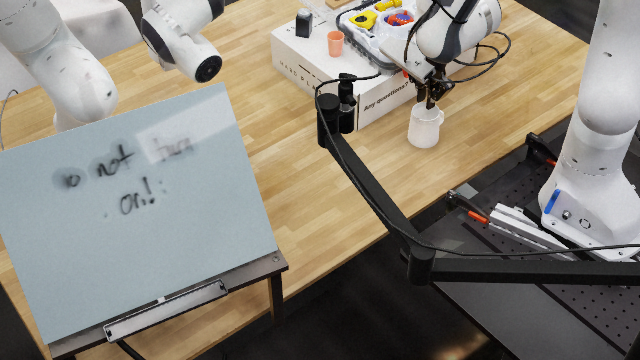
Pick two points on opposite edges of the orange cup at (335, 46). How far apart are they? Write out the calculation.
True size ≈ 6.2 cm
Edges: (335, 31), (335, 57)
Size in the image = 57 − 31 = 26 px
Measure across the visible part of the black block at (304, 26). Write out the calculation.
True size ≈ 7.3 cm
Edges: (304, 8), (304, 37)
Size in the image = 37 − 8 = 29 px
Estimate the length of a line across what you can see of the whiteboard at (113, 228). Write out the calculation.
True size ≈ 39.8 cm
Edges: (12, 262), (256, 182)
Size in the image = √((256 − 12)² + (262 − 182)²) = 257 px
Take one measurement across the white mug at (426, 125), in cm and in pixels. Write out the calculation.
True size ≈ 6.8 cm
Edges: (410, 121), (438, 129)
Size in the image = √((438 − 410)² + (129 − 121)²) = 29 px
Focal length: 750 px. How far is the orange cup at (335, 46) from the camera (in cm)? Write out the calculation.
Depth = focal length × true size / size in the image = 750 × 6.2 / 26 = 178.8 cm
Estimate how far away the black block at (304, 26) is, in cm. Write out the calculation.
Depth = focal length × true size / size in the image = 750 × 7.3 / 29 = 188.8 cm
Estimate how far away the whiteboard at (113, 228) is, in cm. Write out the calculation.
Depth = focal length × true size / size in the image = 750 × 39.8 / 257 = 116.1 cm
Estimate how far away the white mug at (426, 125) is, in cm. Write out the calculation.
Depth = focal length × true size / size in the image = 750 × 6.8 / 29 = 175.9 cm
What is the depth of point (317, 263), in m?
1.509
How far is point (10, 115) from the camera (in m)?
1.820
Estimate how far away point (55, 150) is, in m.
1.136
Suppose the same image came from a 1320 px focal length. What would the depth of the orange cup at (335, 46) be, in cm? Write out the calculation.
Depth = focal length × true size / size in the image = 1320 × 6.2 / 26 = 314.8 cm
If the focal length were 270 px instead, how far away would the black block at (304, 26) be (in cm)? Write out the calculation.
Depth = focal length × true size / size in the image = 270 × 7.3 / 29 = 68.0 cm
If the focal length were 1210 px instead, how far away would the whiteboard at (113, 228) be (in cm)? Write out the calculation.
Depth = focal length × true size / size in the image = 1210 × 39.8 / 257 = 187.4 cm
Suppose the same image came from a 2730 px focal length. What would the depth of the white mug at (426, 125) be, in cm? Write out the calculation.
Depth = focal length × true size / size in the image = 2730 × 6.8 / 29 = 640.1 cm
